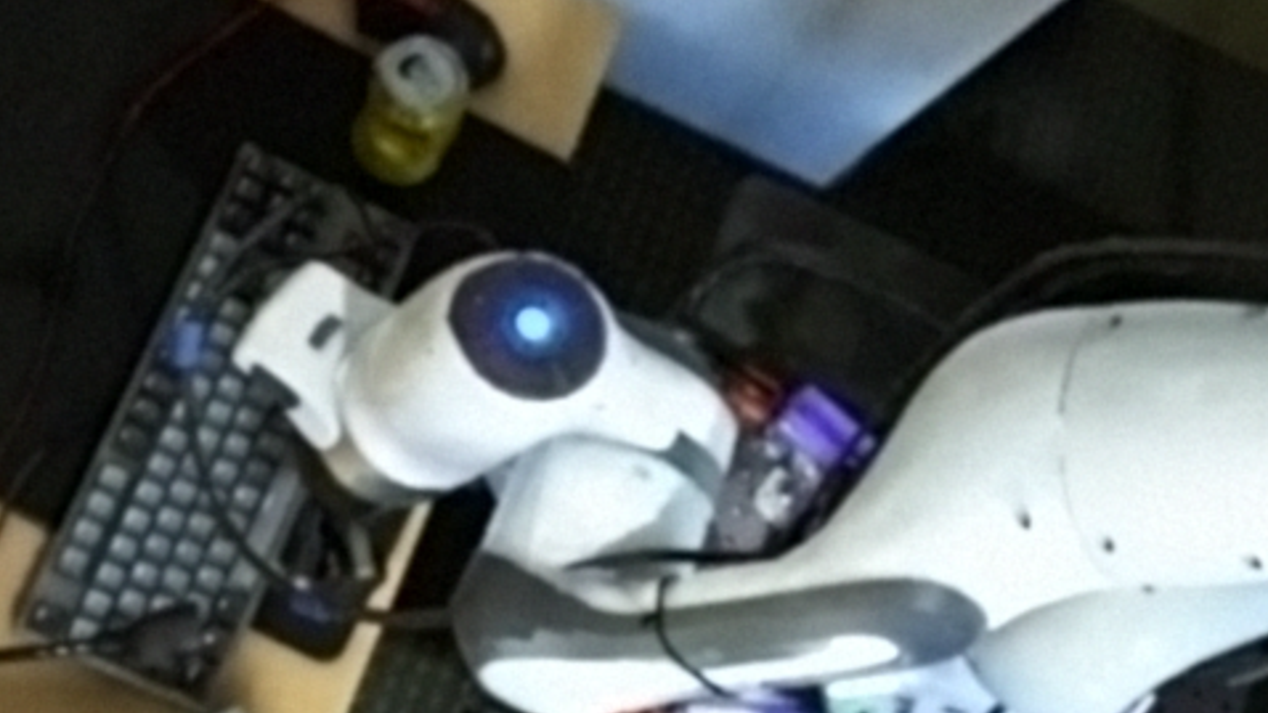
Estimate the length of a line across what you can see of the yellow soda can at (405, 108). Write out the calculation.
True size ≈ 6.2 cm
Endpoints: (368, 96), (458, 126)
Size in the image = sqrt((458 - 368)^2 + (126 - 96)^2) = 95 px
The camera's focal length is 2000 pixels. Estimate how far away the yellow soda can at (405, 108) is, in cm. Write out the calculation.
Distance = focal length * true size / size in the image = 2000 * 6.2 / 95 = 130.5 cm
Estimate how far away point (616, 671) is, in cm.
86.6
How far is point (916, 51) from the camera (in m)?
2.05
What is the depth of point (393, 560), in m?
1.34
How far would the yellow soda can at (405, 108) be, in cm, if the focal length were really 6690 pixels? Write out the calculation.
Distance = focal length * true size / size in the image = 6690 * 6.2 / 95 = 436.6 cm
